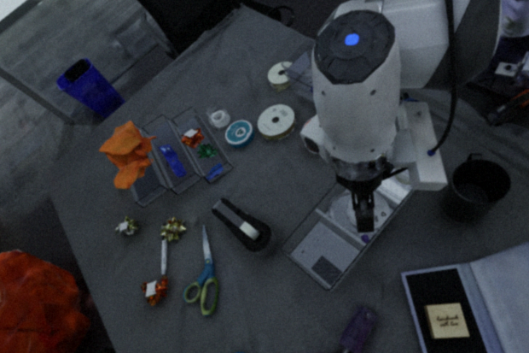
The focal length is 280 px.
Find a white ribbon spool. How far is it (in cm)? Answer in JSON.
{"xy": [281, 120], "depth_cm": 73.0}
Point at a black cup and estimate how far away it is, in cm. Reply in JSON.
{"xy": [472, 186], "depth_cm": 52.4}
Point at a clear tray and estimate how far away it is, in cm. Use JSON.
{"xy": [183, 189], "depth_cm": 70.0}
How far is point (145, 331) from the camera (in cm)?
63.0
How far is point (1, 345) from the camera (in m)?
1.230
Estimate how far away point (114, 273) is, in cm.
71.5
